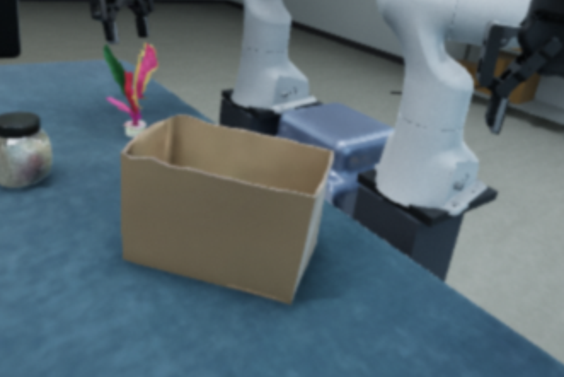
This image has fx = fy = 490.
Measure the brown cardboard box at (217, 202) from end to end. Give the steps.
Actual span ≈ 24.6 cm
Opposite edges: (121, 178), (318, 229)
Span in the image = √((318 − 121)² + (229 − 178)²) = 203 px
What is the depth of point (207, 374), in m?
0.489
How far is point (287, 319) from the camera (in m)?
0.571
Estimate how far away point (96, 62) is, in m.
1.415
